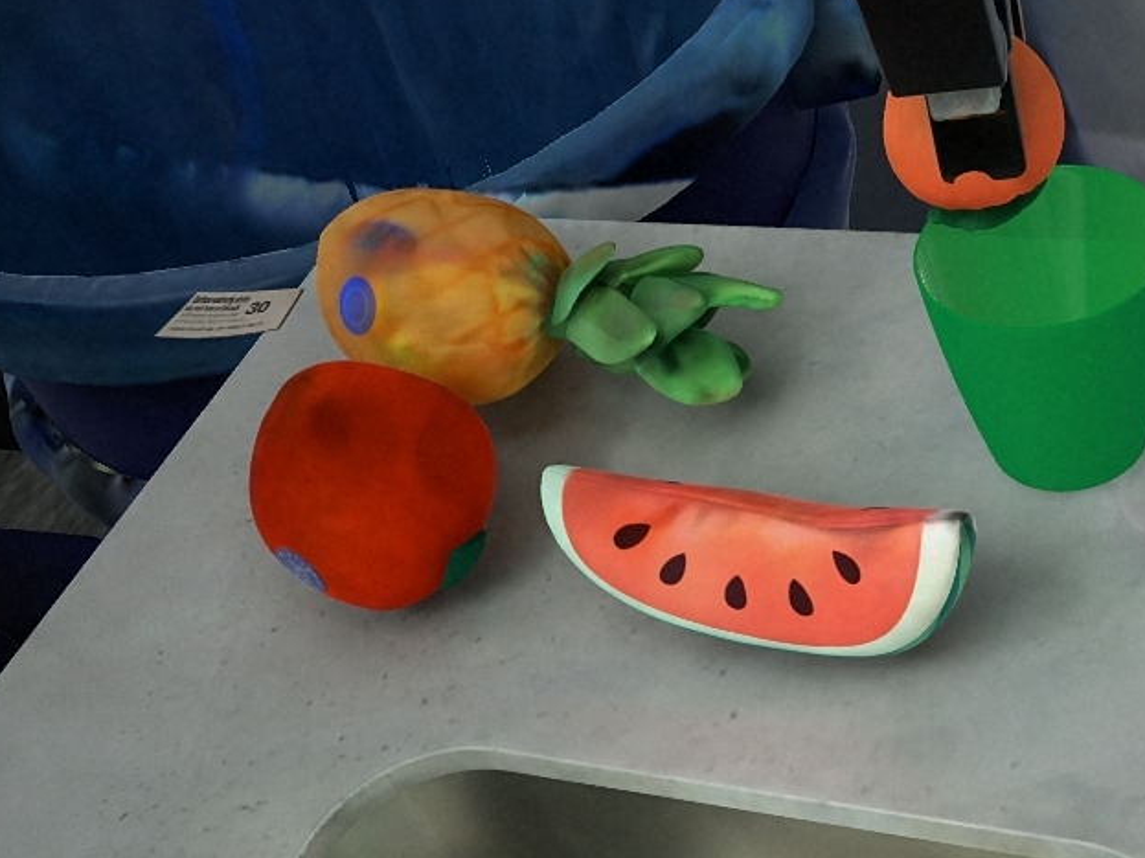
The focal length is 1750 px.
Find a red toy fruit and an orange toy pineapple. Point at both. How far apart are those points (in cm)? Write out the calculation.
Red toy fruit: at (392, 524), depth ≈ 53.4 cm
Orange toy pineapple: at (497, 309), depth ≈ 59.7 cm
Difference across the image ≈ 7.5 cm
Depth difference = 59.7 - 53.4 = 6.3 cm
Straight-line distance = √(difference across the image² + depth difference²) = √(7.5² + 6.3²) = 9.8 cm
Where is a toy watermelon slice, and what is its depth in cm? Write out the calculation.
Pixel: (636, 531)
Edge pixels: (743, 642), (760, 492)
Span in the image = √((760 - 743)² + (642 - 492)²) = 151 px
Actual span ≈ 4.5 cm
Distance from the camera = focal length · actual span / span in the image = 1750 · 4.5 / 151 = 52.2 cm
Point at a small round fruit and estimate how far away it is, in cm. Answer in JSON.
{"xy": [914, 166], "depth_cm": 45.9}
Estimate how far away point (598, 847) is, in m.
0.56
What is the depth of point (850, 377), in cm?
61.3
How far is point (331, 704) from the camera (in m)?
0.55
